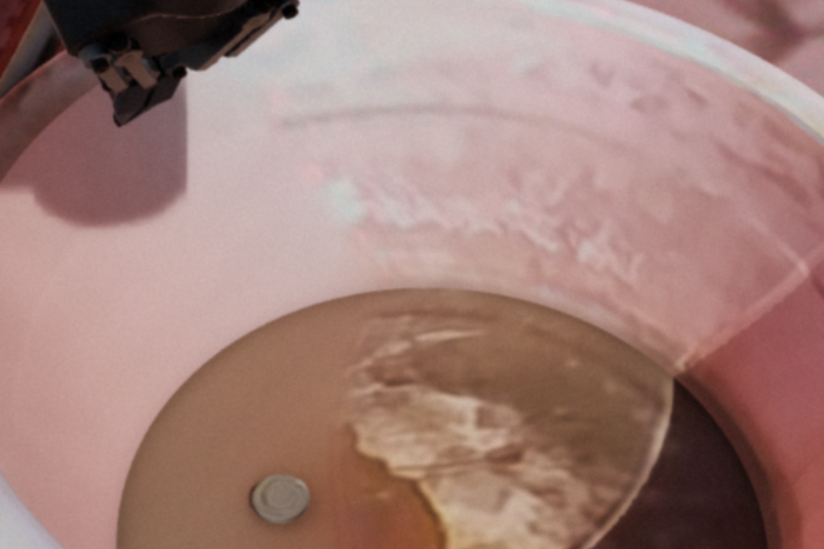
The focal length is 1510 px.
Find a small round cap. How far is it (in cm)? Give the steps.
Location: (276, 491)
Opposite edges: (251, 499), (309, 499)
Size in the image = 309 - 251 = 58 px
Physical size ≈ 2.8 cm
Depth = focal length * physical size / size in the image = 1510 * 2.8 / 58 = 72.9 cm
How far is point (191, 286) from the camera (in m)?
0.802
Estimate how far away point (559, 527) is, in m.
0.783
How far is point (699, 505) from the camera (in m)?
0.810
